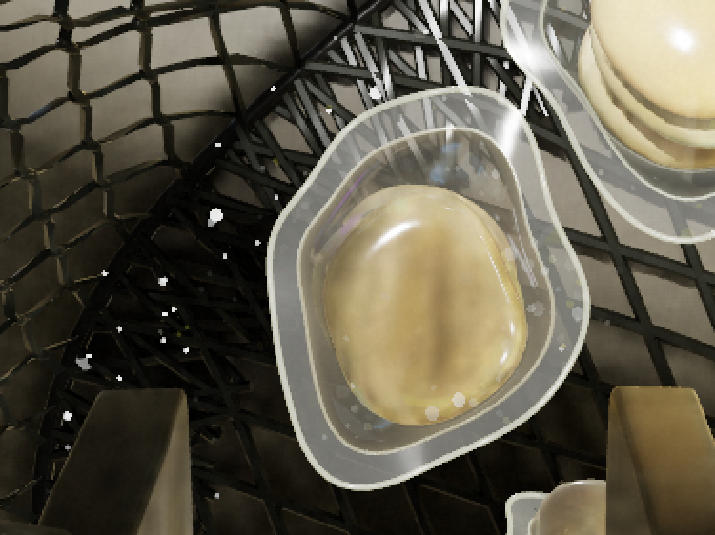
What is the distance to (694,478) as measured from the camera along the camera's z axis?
0.145 m

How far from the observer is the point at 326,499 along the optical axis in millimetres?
253

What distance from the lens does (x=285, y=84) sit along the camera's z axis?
0.815ft

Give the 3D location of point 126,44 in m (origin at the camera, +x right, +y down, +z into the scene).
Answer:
(-0.029, -0.028, 0.254)

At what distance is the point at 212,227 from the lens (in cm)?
25.0

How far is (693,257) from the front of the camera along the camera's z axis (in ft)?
0.791

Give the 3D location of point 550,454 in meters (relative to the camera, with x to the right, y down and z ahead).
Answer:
(0.023, 0.023, 0.245)

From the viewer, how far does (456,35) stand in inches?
9.78

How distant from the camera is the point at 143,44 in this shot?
0.701 feet

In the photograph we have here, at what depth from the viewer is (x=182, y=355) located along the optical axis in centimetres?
25.2

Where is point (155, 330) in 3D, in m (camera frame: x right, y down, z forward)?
(-0.025, 0.008, 0.251)

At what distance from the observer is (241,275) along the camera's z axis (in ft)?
0.816
